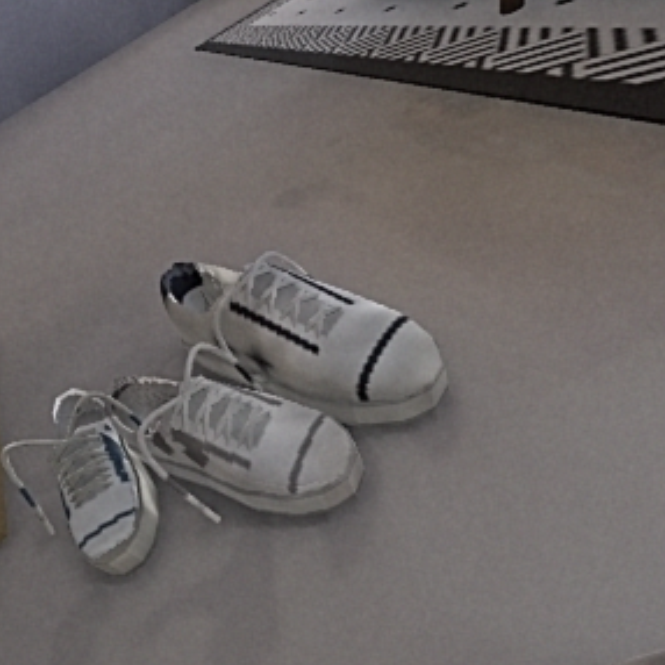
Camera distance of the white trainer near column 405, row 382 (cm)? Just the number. 32
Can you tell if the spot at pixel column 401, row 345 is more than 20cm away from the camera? Yes
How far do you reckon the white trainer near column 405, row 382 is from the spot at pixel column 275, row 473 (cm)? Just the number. 11
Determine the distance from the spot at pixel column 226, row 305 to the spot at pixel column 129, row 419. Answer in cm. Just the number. 13
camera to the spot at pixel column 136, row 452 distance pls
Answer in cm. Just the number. 35
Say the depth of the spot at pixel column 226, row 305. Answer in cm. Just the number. 36
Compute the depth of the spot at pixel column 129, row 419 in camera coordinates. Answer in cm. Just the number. 35
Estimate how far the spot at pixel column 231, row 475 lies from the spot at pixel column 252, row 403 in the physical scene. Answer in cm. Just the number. 5
